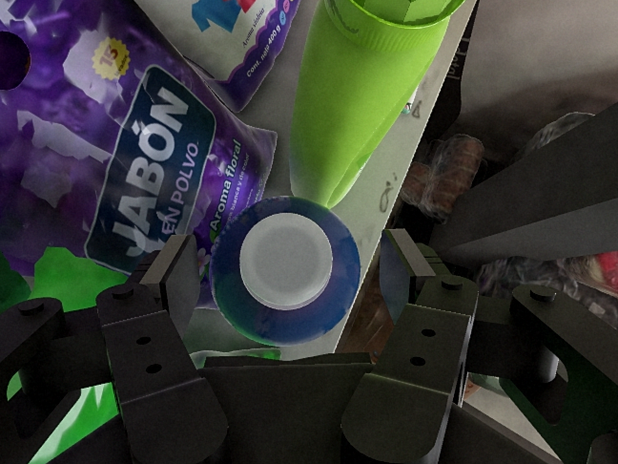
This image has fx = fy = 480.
Q: How far is point x=419, y=25 from me, looking through this camera? Tell me briefly.
A: Depth: 18.4 cm.
Q: which one closer to camera, point x=211, y=49 or point x=545, y=185? Answer in a sentence.
A: Pretty sure it's point x=211, y=49.
Q: Of the two, point x=61, y=348 and point x=204, y=137, which is closest to the camera? Tell me briefly.
A: Looks like point x=61, y=348.
Q: Need depth of point x=228, y=191 from the camera. Tell me briefly.
A: 35.2 cm from the camera.
Q: What distance separates point x=408, y=426 from the camera? Tell me briefly.
A: Approximately 6.0 cm.
